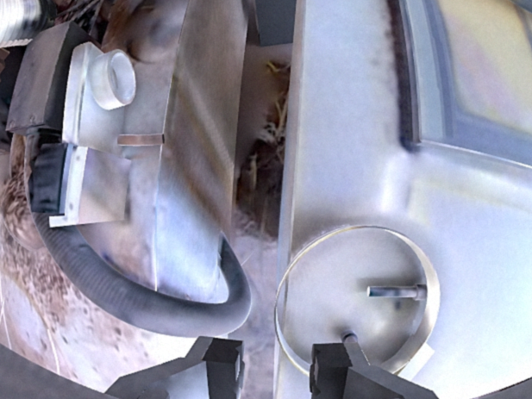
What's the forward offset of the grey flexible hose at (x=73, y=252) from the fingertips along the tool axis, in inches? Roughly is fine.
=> ~6 inches
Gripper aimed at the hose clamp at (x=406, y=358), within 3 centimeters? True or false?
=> false
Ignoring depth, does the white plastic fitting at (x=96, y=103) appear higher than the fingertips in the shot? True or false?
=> true
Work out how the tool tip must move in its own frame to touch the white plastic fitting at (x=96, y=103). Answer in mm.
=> 212 millimeters left, 168 millimeters up and 164 millimeters forward
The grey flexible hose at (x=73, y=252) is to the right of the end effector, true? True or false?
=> false
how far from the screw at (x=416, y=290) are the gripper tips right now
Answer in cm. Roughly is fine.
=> ~8 centimeters
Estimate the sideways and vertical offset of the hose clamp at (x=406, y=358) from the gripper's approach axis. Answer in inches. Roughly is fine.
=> 3 inches right and 1 inch down
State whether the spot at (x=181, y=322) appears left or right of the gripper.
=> left
